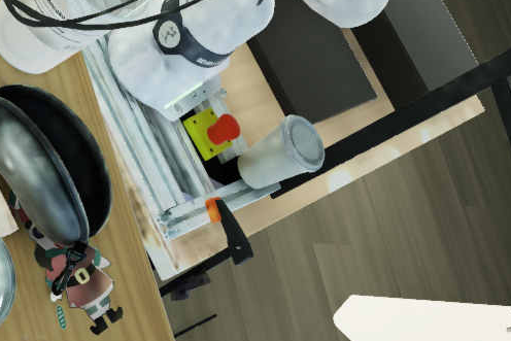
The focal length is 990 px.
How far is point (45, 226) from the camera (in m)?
0.886
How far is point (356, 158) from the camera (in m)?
1.847
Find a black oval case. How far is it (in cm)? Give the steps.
Position in the image: (32, 127)
Opposite edges: (11, 84), (87, 244)
Span in the image = √((87 - 11)² + (244 - 84)²) = 177 px
True span ≈ 16.7 cm
Distance from the camera = focal length · true span / span in the image = 990 · 16.7 / 177 = 93.4 cm
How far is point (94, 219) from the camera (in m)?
0.948
